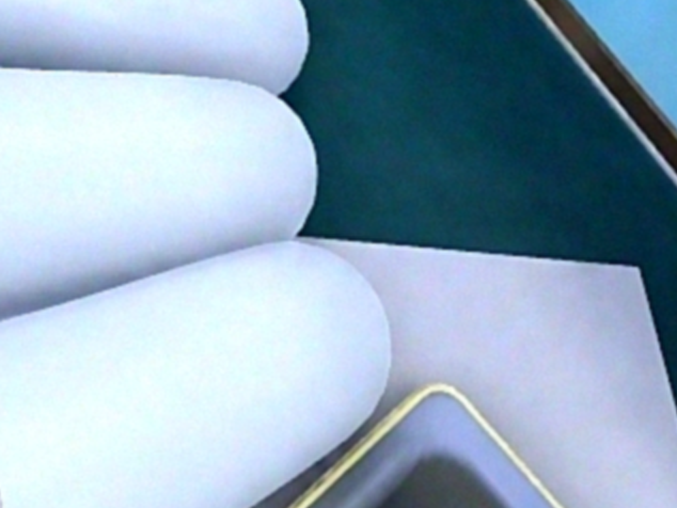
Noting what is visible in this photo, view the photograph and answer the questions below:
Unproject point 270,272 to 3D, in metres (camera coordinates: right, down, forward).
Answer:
(-0.013, 0.003, 0.173)

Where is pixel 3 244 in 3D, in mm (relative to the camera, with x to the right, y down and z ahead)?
(-58, -2, 154)

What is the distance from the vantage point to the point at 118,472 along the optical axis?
13.9 cm

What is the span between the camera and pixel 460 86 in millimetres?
259

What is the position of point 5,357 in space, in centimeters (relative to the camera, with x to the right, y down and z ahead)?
(-5.1, 1.6, 13.8)

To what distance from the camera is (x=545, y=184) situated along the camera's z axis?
252 mm

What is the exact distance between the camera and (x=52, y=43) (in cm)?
18.5

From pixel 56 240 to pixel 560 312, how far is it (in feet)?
0.426

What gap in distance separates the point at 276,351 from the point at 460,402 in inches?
2.17

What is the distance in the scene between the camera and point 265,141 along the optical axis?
0.185 m

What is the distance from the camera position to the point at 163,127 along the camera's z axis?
0.561ft

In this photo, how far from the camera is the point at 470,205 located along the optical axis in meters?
0.241

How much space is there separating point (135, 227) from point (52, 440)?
0.155ft

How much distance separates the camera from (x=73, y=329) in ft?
0.480

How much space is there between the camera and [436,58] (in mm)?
261

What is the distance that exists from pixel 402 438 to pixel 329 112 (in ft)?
0.294
